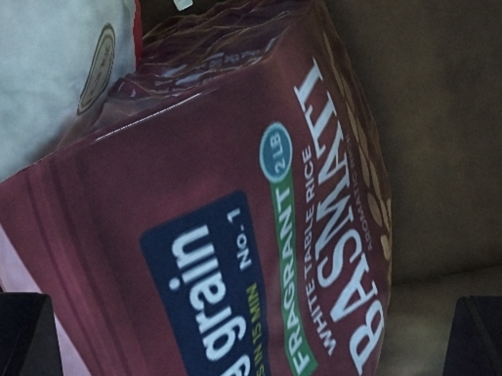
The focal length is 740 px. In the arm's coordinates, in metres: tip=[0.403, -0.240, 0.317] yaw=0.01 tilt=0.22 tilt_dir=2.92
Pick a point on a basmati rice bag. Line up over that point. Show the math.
Basmati rice bag: pixel (169, 216)
Spot straight below the gripper: (366, 0)
Offset right in the picture: about -0.034 m
Offset up in the picture: about -0.021 m
Picture right, in the arm's axes = (cos(yaw), sin(yaw)) = (cos(0.01), sin(0.01)) = (1.000, 0.010)
Picture up, in the arm's axes = (-sin(yaw), cos(yaw)) = (-0.010, 1.000)
Move = offset right * picture right + offset up * picture up = -0.034 * (1.000, 0.010) + (-0.021) * (-0.010, 1.000) = (-0.034, -0.021) m
Goal = tip + move = (0.403, -0.240) + (-0.034, -0.021) = (0.369, -0.261) m
Length of the move = sqrt((-0.034)^2 + (-0.021)^2) = 0.040 m
Already lined up (within 0.02 m)? 0.040 >= 0.02, so no
